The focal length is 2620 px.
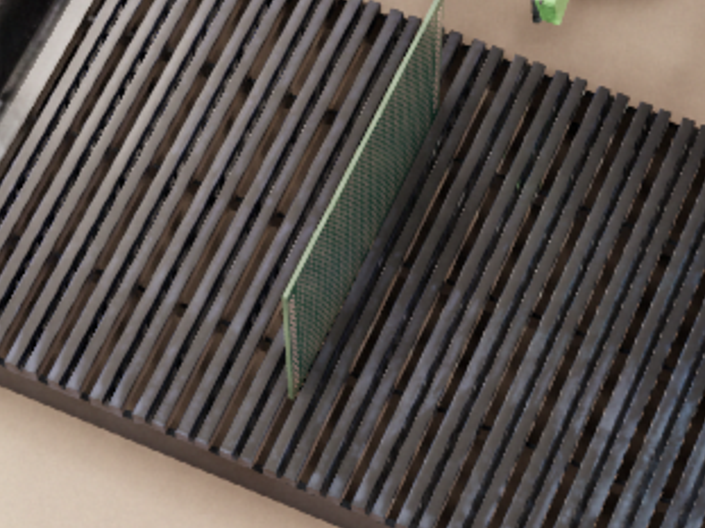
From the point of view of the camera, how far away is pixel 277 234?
0.888 m

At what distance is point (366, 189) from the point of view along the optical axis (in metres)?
0.846

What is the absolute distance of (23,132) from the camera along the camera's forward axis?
0.913 m

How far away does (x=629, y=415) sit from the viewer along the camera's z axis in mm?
858

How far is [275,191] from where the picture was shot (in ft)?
2.937

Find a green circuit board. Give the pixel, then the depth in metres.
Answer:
[313, 316], 0.845 metres

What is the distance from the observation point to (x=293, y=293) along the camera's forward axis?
2.629 feet

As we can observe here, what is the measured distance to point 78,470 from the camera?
881mm

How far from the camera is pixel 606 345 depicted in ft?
2.851
